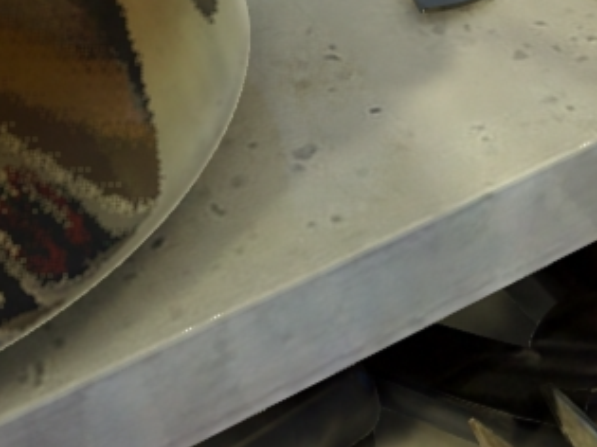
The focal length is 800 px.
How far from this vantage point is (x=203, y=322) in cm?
15.0

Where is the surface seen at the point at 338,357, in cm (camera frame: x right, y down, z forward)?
(0.9, 2.9, 17.6)

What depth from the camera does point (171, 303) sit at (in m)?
0.15

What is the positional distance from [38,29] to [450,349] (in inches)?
7.74

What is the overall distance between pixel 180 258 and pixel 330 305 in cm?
3.1

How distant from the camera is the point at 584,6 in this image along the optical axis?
19.3 centimetres

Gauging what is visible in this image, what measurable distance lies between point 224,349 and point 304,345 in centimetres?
1.9

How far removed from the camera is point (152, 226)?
0.470ft

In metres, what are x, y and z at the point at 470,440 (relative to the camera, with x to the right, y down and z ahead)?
(0.061, 0.077, 0.279)

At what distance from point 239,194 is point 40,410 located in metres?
0.06

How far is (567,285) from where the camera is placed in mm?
273

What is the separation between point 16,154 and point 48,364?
1.89 inches

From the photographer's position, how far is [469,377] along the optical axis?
26.6 cm

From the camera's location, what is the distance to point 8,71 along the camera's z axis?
0.11 m

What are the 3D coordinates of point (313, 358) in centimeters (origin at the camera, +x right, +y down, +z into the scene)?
(0.3, 2.9, 17.2)

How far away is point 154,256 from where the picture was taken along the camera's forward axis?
6.40 inches

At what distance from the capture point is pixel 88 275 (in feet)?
0.45
